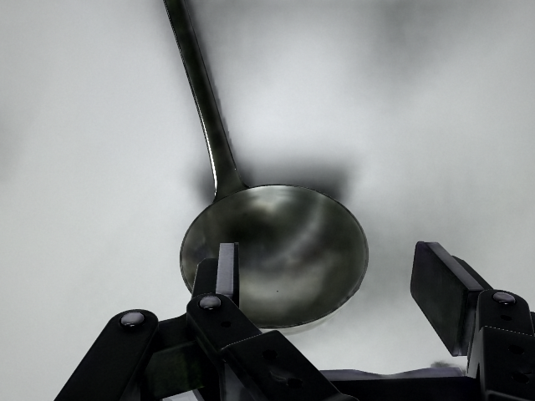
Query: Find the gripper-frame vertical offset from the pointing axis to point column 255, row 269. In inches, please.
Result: 1.6 inches down
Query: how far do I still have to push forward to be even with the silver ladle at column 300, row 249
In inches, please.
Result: About 3.2 inches
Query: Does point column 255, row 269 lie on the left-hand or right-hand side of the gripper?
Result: Left
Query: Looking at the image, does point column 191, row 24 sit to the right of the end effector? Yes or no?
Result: No
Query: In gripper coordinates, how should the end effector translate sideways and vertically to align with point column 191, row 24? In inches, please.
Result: 2.0 inches left; 3.4 inches up
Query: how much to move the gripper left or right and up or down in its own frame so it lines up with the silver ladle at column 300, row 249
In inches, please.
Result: 0.1 inches right; 1.2 inches down
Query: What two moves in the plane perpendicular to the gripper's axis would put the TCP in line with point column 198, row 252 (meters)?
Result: 0.052 meters left; 0.025 meters down
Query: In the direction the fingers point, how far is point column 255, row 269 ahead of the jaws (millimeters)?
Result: About 77 millimeters
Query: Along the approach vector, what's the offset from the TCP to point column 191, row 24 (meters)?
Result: About 0.076 meters
